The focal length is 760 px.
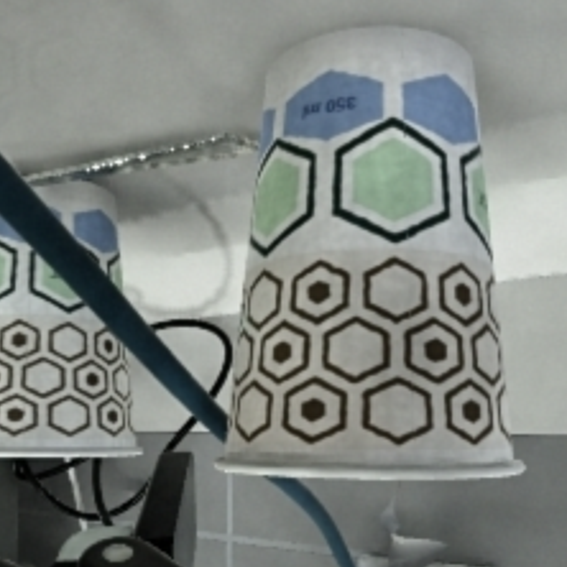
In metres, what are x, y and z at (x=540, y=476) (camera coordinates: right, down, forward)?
(0.180, 0.137, 0.527)

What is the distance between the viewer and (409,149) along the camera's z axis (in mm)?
203

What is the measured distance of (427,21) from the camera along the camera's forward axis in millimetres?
211

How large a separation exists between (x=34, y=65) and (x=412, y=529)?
46.3cm

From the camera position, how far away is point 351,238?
0.643 ft

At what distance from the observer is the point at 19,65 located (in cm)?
23.0

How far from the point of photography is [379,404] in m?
0.183

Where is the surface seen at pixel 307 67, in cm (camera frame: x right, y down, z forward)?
(0.6, -5.5, 21.5)

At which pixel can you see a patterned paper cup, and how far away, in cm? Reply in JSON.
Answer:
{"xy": [338, 386], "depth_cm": 18.6}

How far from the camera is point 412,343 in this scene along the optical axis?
18.8 cm

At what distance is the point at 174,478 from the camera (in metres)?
0.135

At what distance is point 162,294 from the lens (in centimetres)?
60.7

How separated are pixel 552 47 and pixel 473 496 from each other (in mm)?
401
